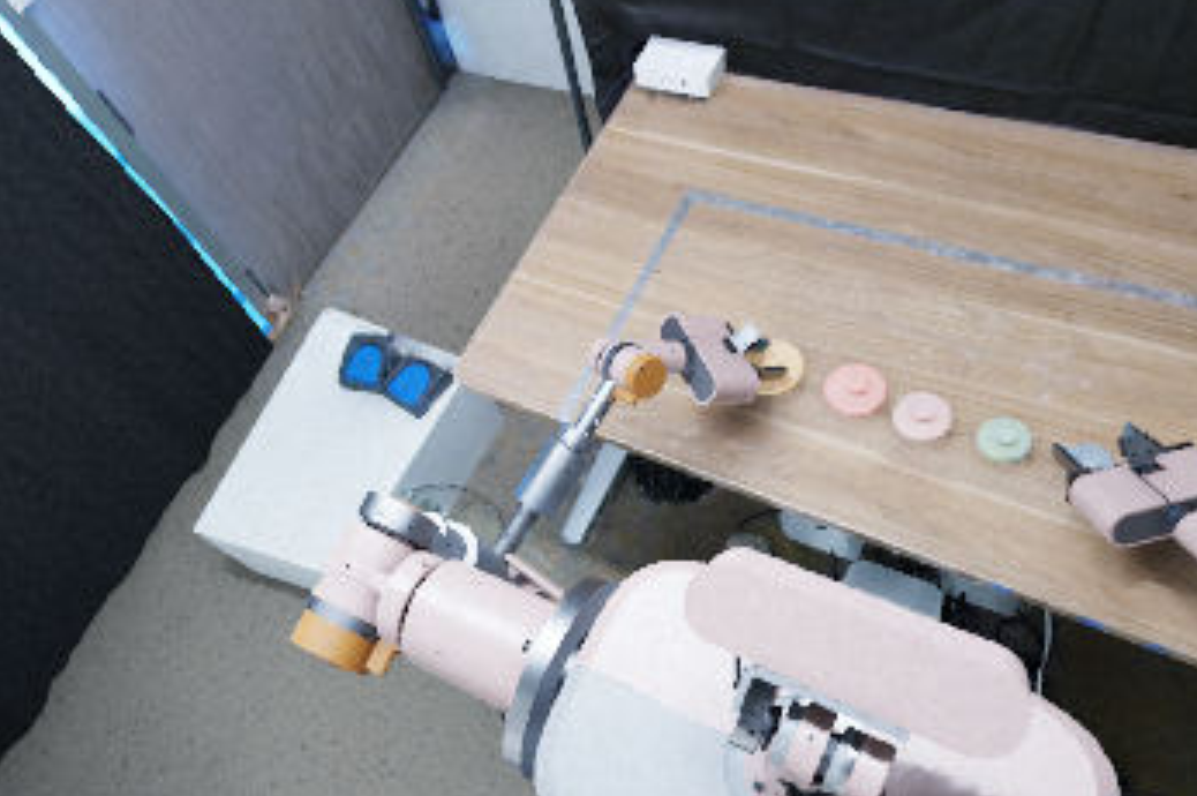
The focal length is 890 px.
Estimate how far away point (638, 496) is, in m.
2.24
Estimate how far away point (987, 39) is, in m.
1.29
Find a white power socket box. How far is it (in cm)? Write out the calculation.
Position in the image: (662, 53)
Edge pixels: (637, 59), (722, 74)
Apparent span = sqrt((722 - 637)^2 + (74 - 59)^2) = 86 px
Physical span: about 15.4 cm
Depth = focal length * physical span / apparent span = 890 * 15.4 / 86 = 159.4 cm
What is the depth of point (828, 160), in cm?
144.9
